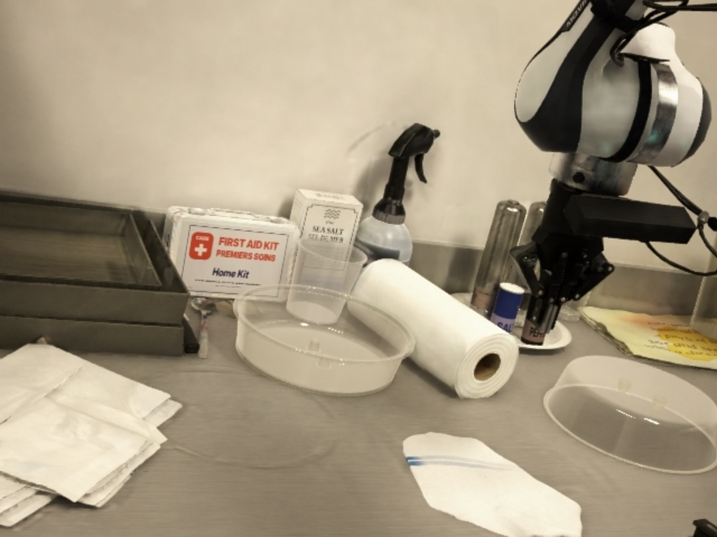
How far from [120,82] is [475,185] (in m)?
0.633

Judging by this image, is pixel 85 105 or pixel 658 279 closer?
pixel 85 105

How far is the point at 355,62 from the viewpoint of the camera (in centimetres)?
163.0

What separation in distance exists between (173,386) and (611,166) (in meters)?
0.590

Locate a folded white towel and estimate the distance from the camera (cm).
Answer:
(14,377), 117.7 cm

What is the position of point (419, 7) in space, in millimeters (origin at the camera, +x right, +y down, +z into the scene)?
(97, -415, 1634)

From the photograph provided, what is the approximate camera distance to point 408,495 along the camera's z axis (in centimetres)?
115.1

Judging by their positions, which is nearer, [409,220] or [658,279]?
[409,220]

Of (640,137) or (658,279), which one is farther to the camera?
(658,279)

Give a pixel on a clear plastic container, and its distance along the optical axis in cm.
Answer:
(323,338), 152.1 cm

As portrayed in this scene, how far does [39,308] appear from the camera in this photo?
126.6cm

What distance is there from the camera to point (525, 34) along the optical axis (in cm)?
171.8

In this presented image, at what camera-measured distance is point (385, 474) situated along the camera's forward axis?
3.879 ft

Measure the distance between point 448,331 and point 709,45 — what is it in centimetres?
82.0

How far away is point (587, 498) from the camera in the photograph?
4.070ft

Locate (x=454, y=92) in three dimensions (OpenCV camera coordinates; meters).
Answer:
(0.159, -0.293, 1.711)

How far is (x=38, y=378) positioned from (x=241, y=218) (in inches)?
18.61

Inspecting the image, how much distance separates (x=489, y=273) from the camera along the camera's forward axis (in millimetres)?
1697

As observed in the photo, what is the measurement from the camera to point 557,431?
1406 mm
